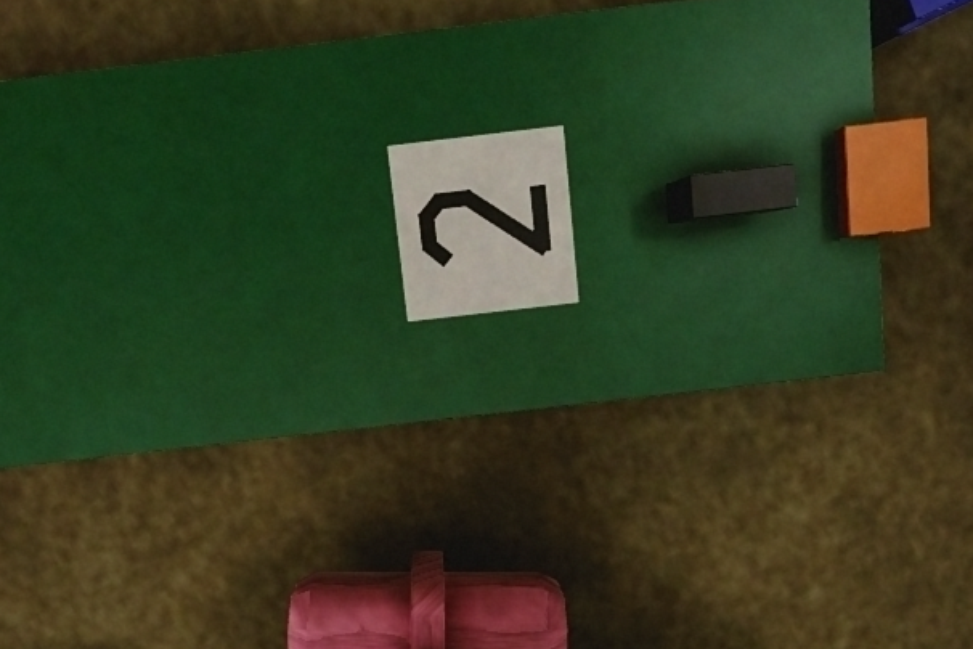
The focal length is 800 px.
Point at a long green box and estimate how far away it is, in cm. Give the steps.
Pixel: (333, 211)
Opposite edges: (313, 43), (359, 428)
Span in the image = sqrt((359 - 313)**2 + (428 - 43)**2) = 388 px
Actual span ~ 8.8 cm
Depth = focal length * actual span / span in the image = 800 * 8.8 / 388 = 18.1 cm
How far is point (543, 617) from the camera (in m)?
0.193
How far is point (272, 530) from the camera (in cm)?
25.1
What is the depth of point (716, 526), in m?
0.251
